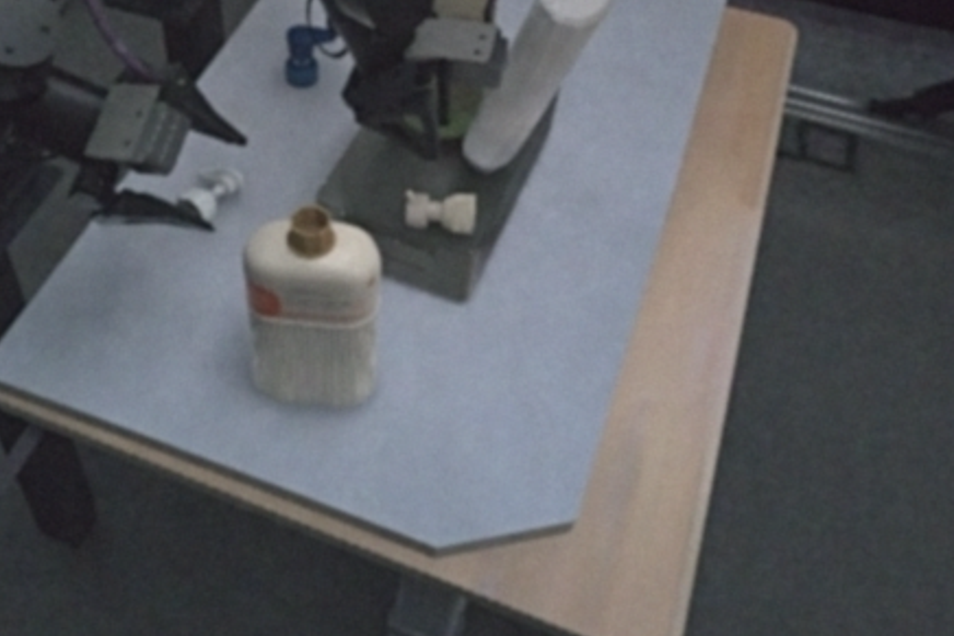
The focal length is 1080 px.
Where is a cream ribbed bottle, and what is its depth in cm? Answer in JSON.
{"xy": [300, 269], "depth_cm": 75.7}
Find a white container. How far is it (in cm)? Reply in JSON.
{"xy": [563, 9], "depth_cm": 87.5}
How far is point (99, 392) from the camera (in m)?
0.894
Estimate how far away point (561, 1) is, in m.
0.882
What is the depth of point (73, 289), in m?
0.967
